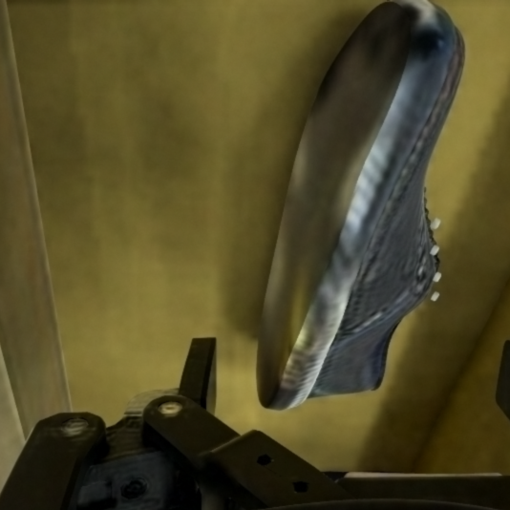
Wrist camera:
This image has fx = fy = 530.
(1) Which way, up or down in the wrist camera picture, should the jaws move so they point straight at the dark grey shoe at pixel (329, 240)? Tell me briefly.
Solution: Up.
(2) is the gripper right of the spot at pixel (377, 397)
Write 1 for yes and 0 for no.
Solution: 0
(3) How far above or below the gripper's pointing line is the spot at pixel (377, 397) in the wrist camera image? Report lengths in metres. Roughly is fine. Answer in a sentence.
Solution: That's 0.14 m down, gripper frame.
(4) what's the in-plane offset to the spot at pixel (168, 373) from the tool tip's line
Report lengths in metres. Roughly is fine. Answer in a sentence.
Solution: Shift it 0.09 m to the left and 0.11 m down.
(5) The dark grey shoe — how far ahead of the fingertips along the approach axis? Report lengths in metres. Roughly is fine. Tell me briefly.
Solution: 0.05 m from the fingertips.
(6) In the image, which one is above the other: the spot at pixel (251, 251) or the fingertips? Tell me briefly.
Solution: The spot at pixel (251, 251) appears above the fingertips in the image.
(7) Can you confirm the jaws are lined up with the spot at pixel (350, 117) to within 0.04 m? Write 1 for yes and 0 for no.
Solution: 0
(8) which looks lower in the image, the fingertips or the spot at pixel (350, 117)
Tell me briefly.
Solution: In the image, the fingertips appear lower than the spot at pixel (350, 117).
